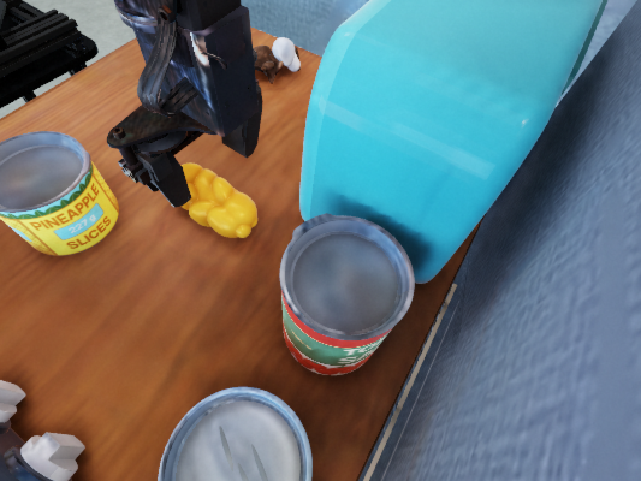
the yellow-orange lumpy toy at pixel (215, 206) camera range ... 10.6 inches
point (221, 343) camera range ... 9.4 inches
point (11, 340) depth value ... 9.0 inches
direct distance point (221, 343)–the yellow-orange lumpy toy at pixel (215, 206) ... 3.9 inches
farther item, point (251, 149) vs point (223, 120) ... Point (251, 149)
